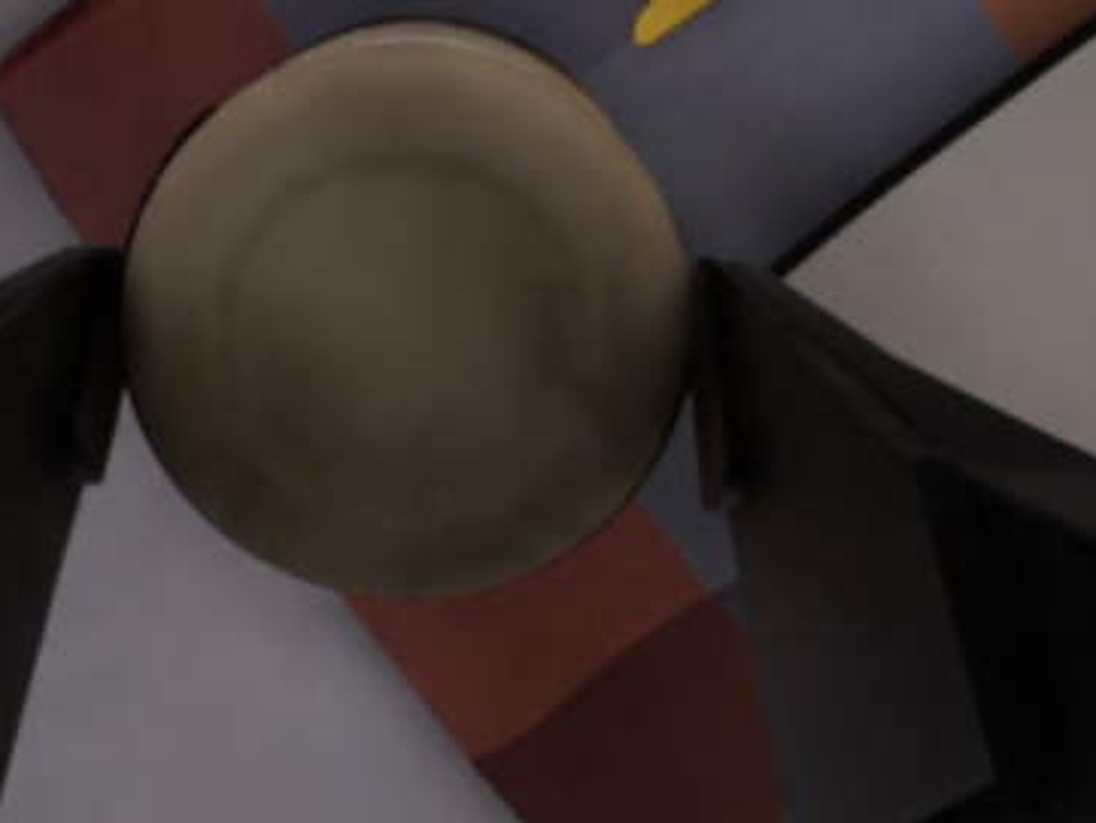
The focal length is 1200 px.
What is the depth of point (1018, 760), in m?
0.073
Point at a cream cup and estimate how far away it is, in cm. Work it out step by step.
Position in the image: (475, 280)
Edge pixels: (164, 470), (644, 170)
Size in pixels = √((644 − 164)² + (470 − 170)²) = 566 px
Physical size ≈ 6.6 cm
Distance from the camera = focal length × physical size / size in pixels = 1200 × 6.6 / 566 = 14.0 cm
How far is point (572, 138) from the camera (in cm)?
13.5
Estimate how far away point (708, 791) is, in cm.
25.1
